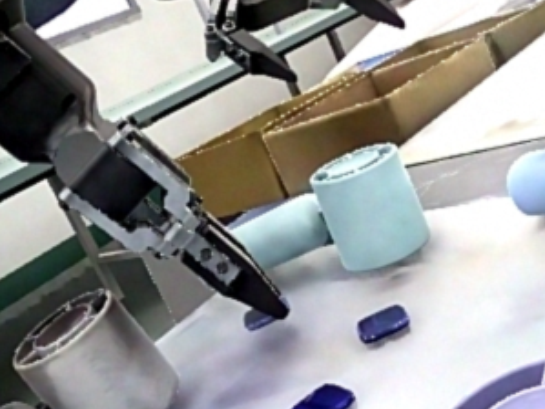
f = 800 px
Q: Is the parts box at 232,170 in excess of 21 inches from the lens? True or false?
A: true
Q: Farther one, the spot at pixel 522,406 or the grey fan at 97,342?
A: the grey fan at 97,342
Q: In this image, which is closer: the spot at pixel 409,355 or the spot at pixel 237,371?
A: the spot at pixel 409,355
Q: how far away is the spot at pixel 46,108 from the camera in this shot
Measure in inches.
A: 13.8 inches
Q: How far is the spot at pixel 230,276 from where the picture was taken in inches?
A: 14.8 inches
